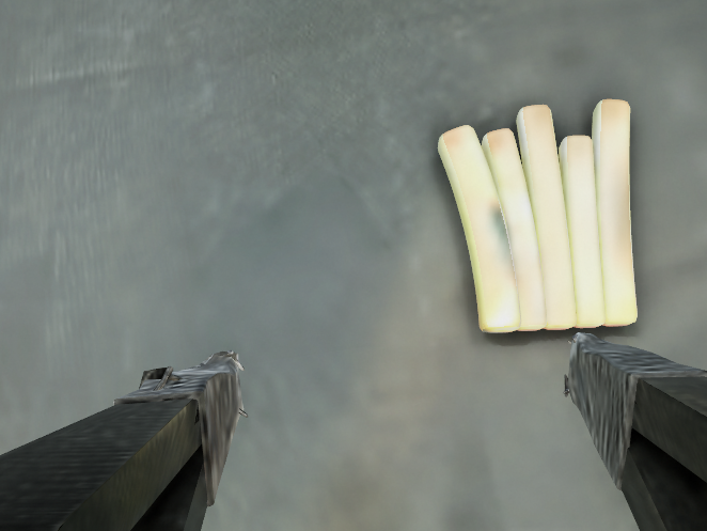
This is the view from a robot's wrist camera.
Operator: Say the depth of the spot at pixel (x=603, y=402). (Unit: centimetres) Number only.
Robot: 13.1
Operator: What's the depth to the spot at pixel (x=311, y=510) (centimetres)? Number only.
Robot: 19.5
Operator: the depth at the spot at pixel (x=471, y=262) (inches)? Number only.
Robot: 8.0
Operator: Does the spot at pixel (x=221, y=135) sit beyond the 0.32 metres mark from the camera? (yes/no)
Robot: no
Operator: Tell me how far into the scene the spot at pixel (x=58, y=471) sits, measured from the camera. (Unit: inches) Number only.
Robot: 3.5
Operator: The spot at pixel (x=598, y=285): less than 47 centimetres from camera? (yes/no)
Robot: yes
